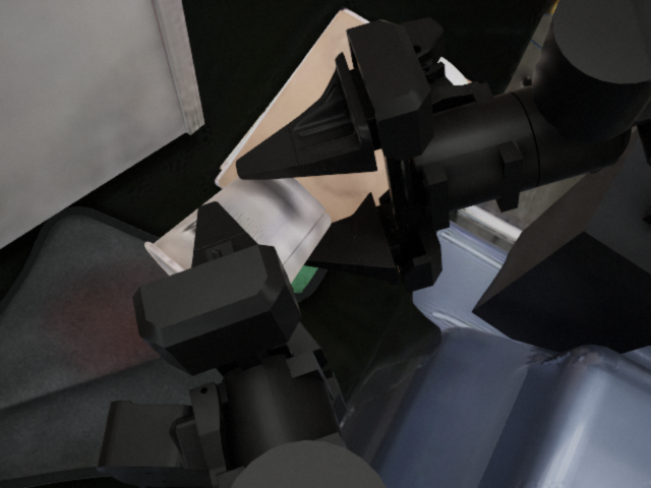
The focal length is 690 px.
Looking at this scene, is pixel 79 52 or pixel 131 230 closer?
pixel 79 52

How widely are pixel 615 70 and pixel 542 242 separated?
1.591 feet

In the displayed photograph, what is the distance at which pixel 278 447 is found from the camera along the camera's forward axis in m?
0.230

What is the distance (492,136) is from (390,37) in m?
0.084

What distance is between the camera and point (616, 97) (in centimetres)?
30.3

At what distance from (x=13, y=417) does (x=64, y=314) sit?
0.083 meters

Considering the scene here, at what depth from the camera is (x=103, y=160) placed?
1.673ft

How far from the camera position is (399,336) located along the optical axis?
62.3 centimetres

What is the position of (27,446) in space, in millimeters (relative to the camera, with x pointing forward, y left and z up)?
(508, 219, -149)

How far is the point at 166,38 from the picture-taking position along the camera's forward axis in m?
0.431

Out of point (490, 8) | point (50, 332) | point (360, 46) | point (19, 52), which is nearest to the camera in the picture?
point (360, 46)

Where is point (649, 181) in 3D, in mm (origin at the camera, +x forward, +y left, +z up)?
(621, -291, 56)

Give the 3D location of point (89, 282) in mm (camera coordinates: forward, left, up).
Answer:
(536, 183, -30)

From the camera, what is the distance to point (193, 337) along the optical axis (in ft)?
0.885

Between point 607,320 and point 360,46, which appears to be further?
point 607,320

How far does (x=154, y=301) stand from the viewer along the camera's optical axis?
0.900 feet

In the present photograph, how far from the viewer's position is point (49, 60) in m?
0.383

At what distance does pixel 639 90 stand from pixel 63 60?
0.300 m

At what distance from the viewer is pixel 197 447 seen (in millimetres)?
314

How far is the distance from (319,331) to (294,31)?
0.280m

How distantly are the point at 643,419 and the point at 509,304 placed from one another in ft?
1.042

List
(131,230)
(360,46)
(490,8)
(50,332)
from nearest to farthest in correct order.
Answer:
1. (360,46)
2. (50,332)
3. (131,230)
4. (490,8)

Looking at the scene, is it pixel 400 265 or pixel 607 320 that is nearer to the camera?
pixel 400 265
